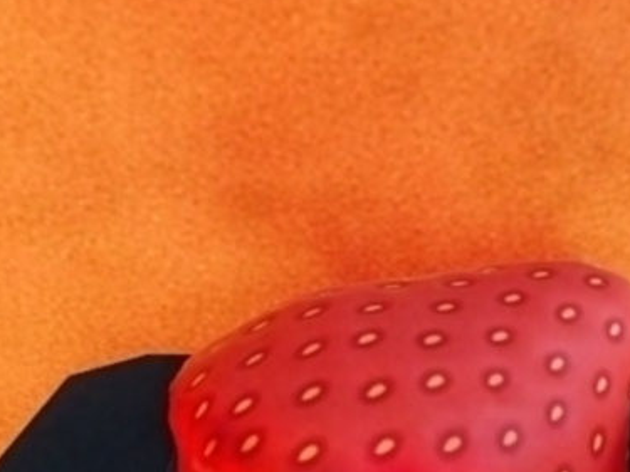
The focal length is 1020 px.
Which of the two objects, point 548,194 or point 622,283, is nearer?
point 622,283

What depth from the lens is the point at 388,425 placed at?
0.232ft

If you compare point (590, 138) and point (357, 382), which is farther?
point (590, 138)

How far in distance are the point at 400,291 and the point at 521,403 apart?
1.4 centimetres

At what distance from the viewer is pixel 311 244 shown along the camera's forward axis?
0.387 ft

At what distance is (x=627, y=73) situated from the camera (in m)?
0.106

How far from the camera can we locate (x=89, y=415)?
8.1 cm

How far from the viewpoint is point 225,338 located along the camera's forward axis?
86 mm

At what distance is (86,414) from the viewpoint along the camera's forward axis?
8.2cm

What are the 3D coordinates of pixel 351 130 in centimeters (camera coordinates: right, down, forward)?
(0.4, -1.1, 11.0)

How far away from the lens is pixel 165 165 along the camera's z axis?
4.47 inches

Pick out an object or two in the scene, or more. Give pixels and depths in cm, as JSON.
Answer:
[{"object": "red strawberry", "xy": [477, 462], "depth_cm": 7.0}]

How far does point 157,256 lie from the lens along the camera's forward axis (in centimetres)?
12.0

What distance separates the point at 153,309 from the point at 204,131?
25mm

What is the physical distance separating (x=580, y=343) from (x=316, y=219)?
0.043 m

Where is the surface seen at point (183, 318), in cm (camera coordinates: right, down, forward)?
(-1.6, 1.0, 12.4)

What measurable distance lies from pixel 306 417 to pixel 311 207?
0.046m
